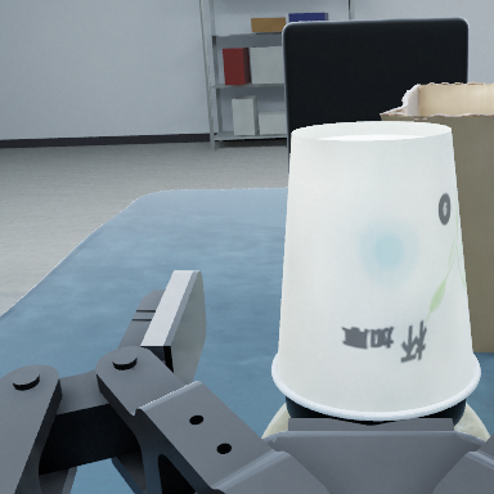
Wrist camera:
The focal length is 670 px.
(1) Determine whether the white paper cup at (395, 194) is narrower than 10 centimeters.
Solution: Yes.
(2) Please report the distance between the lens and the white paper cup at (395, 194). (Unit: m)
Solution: Close to 0.198 meters.
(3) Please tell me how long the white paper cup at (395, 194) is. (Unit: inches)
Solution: Approximately 4.1 inches.
